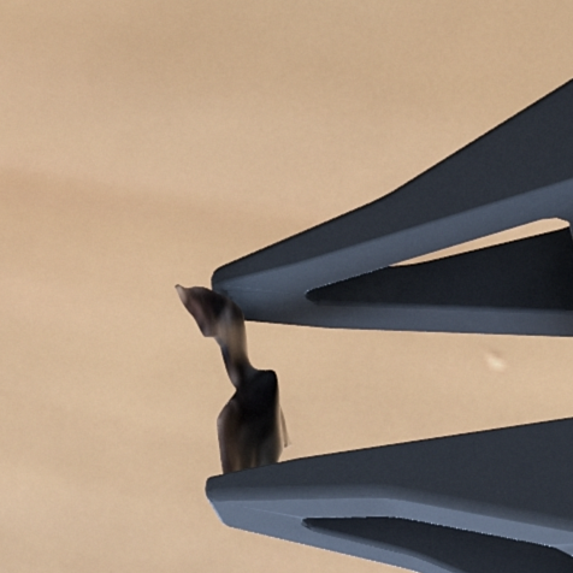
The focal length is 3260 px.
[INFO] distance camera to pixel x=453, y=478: 49.0 cm
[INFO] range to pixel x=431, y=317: 54.2 cm
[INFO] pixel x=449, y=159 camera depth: 51.2 cm
